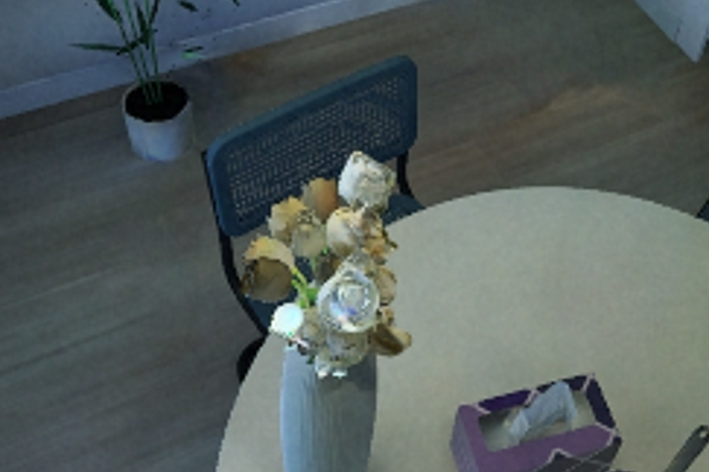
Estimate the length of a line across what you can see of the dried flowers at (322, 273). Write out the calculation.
True size ≈ 21.1 cm
Opposite edges: (314, 180), (332, 372)
Size in pixels = √((332 - 314)² + (372 - 180)²) = 193 px
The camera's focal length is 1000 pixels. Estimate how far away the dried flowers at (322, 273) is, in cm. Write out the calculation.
Distance from the camera = focal length × true size / size in pixels = 1000 × 21.1 / 193 = 109.3 cm
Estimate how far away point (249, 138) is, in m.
1.817
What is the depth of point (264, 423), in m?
1.523
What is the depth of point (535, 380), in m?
1.631
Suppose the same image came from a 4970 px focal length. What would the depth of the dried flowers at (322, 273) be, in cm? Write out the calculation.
Distance from the camera = focal length × true size / size in pixels = 4970 × 21.1 / 193 = 543.4 cm
